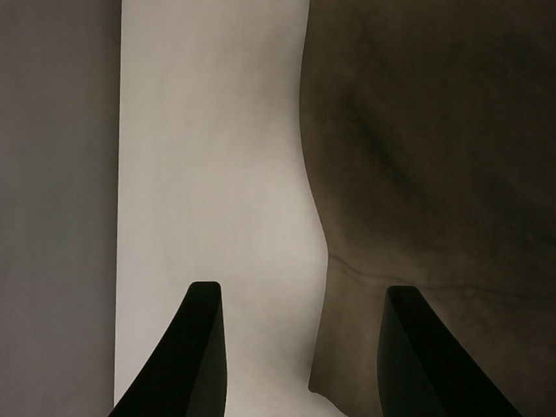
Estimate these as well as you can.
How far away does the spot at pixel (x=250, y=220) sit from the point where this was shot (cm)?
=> 17.0 cm.
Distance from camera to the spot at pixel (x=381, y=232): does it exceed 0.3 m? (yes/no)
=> No.
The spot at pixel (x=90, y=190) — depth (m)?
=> 0.188 m.
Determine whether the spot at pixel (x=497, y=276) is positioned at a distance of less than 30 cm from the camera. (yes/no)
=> Yes.
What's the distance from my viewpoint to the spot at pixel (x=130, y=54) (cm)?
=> 17.6 cm.
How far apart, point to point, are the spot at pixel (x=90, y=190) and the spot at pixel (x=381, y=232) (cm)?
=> 10.4 cm.
